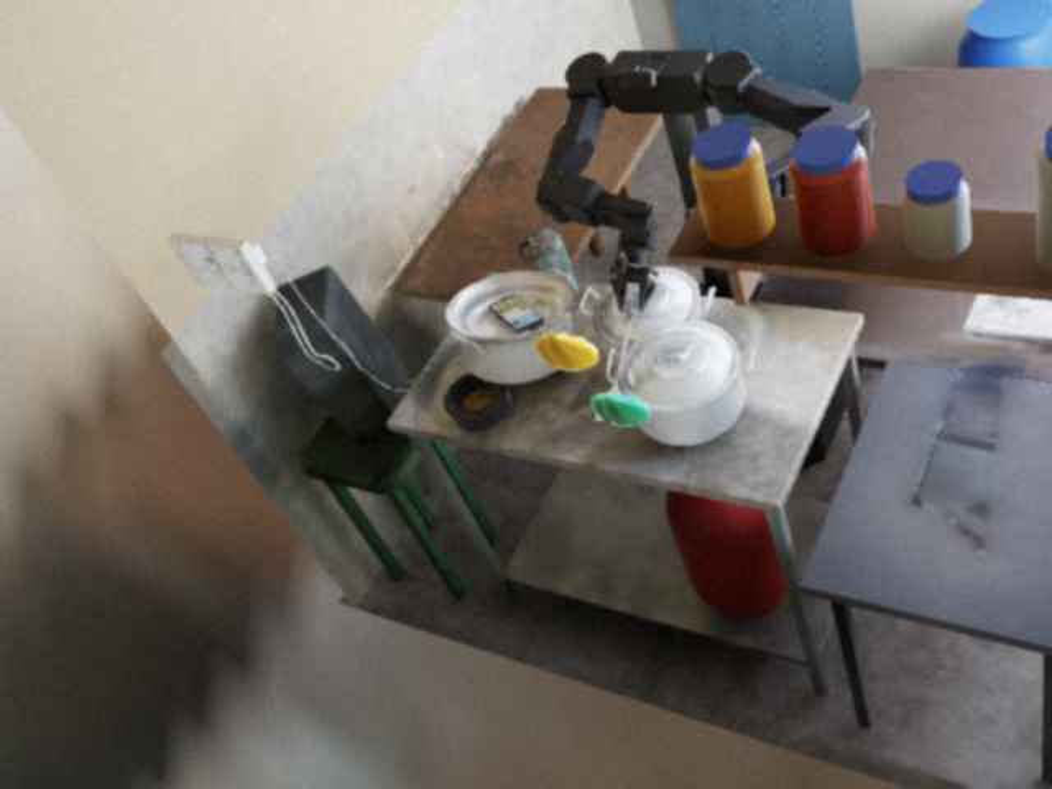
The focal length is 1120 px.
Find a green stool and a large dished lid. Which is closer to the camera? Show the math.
Green stool: pixel (332, 444), depth: about 338.0 cm
Large dished lid: pixel (543, 293), depth: about 293.8 cm
Comparison: 293.8 < 338.0
Closer: large dished lid
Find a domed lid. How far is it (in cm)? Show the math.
Position in the image: (671, 380)
Edges: (621, 386), (737, 347)
Size in pixels = sqrt((737 - 621)^2 + (386 - 347)^2) = 122 px
Real size: about 27.1 cm
Distance from the camera = focal length * real size / size in pixels = 1120 * 27.1 / 122 = 248.8 cm
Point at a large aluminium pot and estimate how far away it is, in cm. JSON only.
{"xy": [697, 426], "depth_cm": 247.1}
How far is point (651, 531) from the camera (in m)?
3.44
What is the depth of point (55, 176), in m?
2.60
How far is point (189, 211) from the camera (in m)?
2.94
